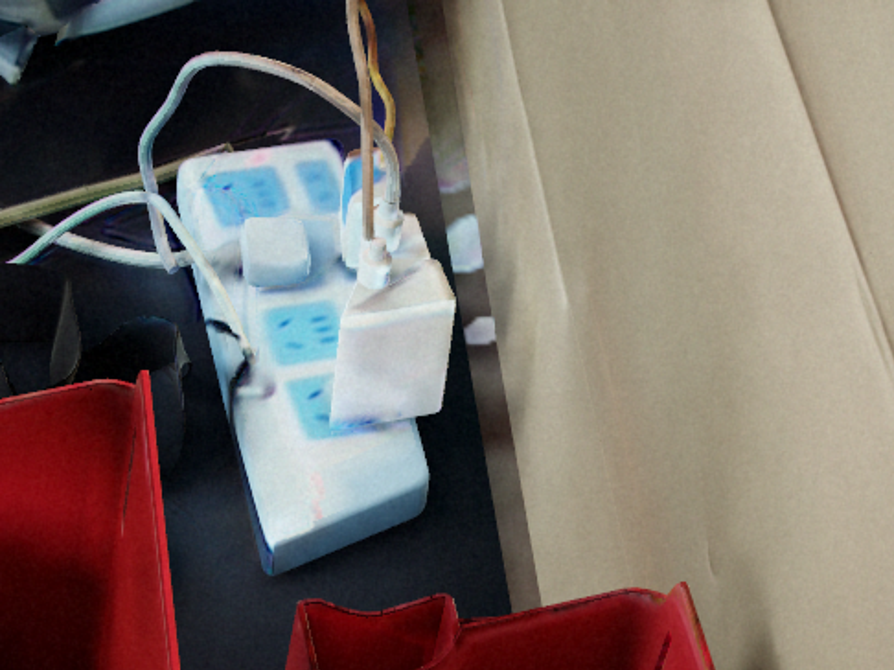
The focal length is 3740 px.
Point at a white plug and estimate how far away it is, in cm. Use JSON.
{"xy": [275, 249], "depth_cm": 152.5}
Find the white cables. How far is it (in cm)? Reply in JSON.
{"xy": [114, 199], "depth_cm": 152.6}
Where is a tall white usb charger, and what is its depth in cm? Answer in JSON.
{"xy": [381, 369], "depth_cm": 146.0}
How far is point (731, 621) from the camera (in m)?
1.142
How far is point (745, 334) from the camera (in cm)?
111.8
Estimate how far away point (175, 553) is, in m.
1.451
